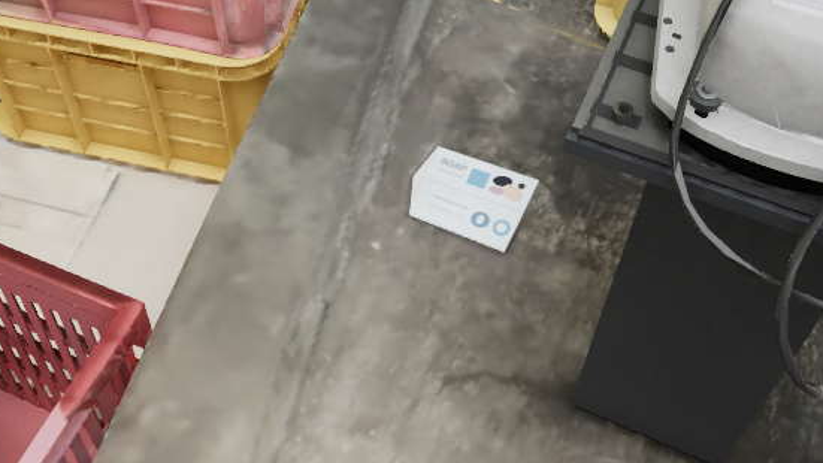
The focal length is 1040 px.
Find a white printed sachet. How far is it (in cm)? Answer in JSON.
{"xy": [478, 185], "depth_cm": 108.2}
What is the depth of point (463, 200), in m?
1.070
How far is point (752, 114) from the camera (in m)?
0.561
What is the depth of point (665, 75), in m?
0.585
